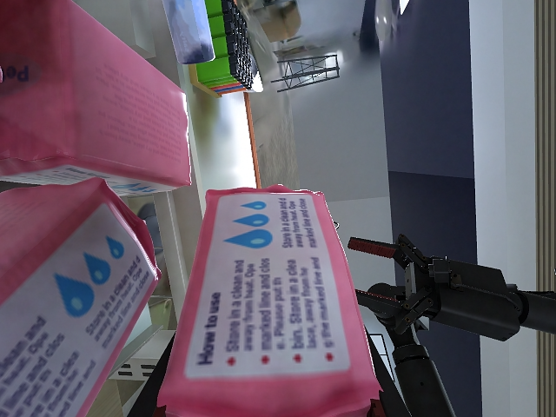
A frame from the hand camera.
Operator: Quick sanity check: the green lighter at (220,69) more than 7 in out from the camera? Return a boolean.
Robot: True
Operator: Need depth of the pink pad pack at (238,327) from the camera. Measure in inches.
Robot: 4.4 in.
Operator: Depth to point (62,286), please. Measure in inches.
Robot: 4.8 in.
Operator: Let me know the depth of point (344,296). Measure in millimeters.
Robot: 123 mm.
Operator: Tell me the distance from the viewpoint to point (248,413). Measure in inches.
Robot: 3.7 in.
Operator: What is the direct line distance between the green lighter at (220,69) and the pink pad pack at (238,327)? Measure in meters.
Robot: 0.319 m.
